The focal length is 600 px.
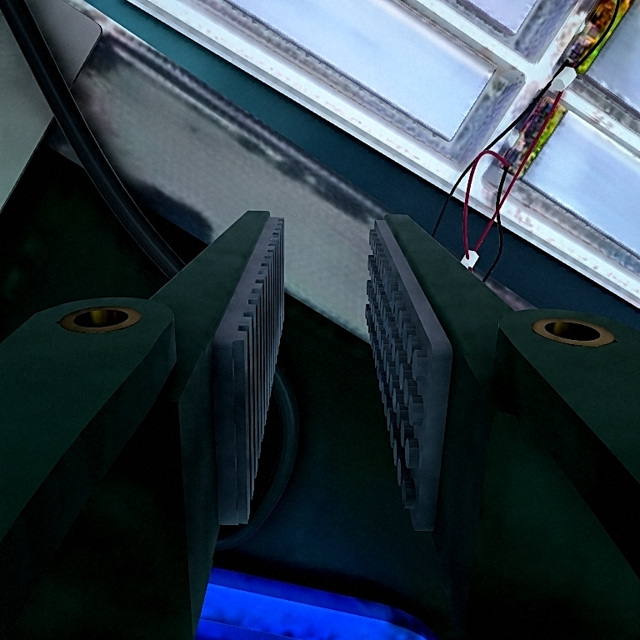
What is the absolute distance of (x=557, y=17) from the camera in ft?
0.55

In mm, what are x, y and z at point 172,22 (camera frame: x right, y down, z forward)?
(-41, -83, 167)

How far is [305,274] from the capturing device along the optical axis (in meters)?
0.20

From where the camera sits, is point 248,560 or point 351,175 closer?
point 351,175

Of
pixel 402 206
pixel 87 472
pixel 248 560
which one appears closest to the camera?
pixel 87 472

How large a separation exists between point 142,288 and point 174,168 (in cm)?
4.9

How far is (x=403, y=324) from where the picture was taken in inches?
2.72

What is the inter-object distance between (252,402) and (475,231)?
0.497 feet

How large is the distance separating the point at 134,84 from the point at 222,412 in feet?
0.51

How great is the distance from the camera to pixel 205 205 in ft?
0.64

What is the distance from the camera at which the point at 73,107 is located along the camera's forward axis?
174 mm

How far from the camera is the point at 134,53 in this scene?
18.0 cm

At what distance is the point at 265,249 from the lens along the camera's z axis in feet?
0.30

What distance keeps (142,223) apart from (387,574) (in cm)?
18.3

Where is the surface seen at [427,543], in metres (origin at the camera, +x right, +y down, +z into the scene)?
(0.046, 0.097, 0.260)

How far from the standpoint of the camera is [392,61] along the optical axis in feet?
0.55

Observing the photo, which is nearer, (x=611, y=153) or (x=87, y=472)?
(x=87, y=472)
